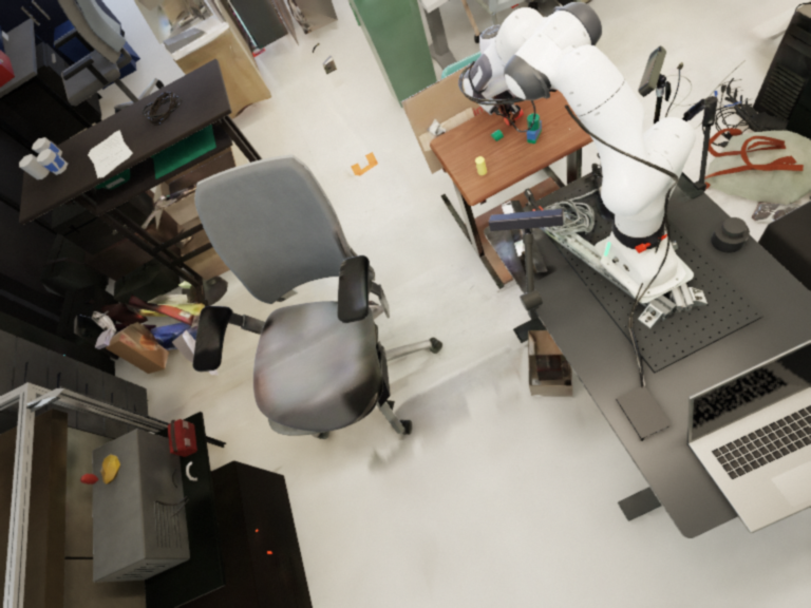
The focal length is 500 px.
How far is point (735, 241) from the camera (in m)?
1.312
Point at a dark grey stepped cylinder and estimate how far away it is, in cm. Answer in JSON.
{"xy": [724, 234], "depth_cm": 132.5}
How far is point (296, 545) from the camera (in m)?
2.003
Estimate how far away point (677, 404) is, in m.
1.218
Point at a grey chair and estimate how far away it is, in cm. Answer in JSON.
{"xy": [315, 362], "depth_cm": 176.4}
